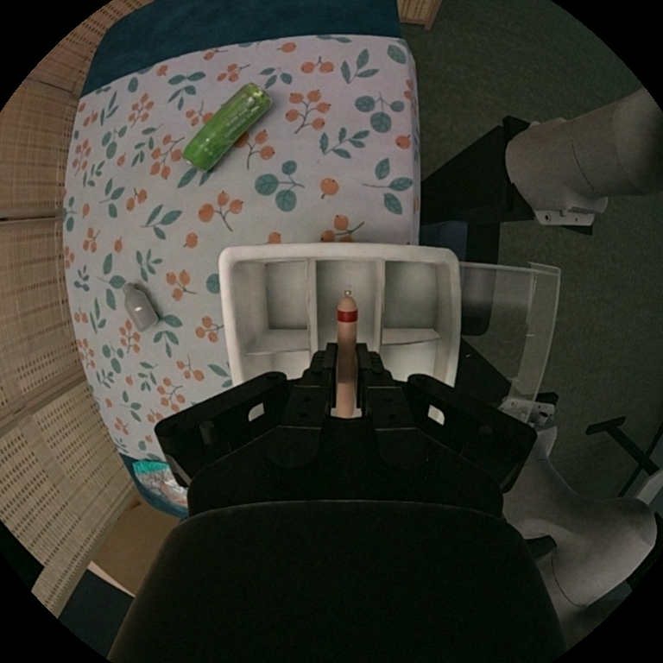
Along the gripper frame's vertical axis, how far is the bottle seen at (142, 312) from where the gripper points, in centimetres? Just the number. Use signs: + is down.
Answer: 2.3
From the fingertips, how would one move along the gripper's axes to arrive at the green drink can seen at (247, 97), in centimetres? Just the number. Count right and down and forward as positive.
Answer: -13.4, -28.8, 20.4
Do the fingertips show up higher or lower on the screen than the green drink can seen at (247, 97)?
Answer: lower
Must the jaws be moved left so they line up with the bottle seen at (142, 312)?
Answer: yes
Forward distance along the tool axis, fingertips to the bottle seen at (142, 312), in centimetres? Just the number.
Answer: 22.2
